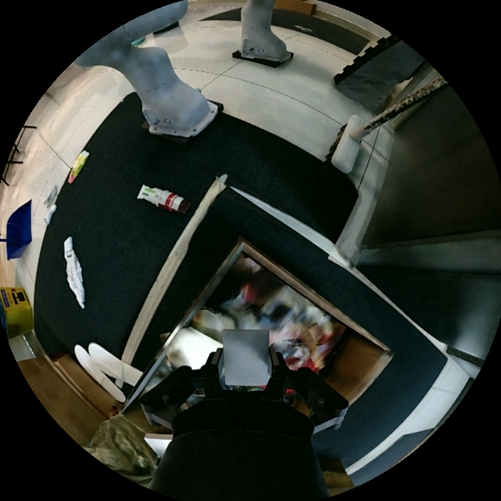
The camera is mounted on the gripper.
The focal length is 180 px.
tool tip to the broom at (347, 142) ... 443 millimeters.
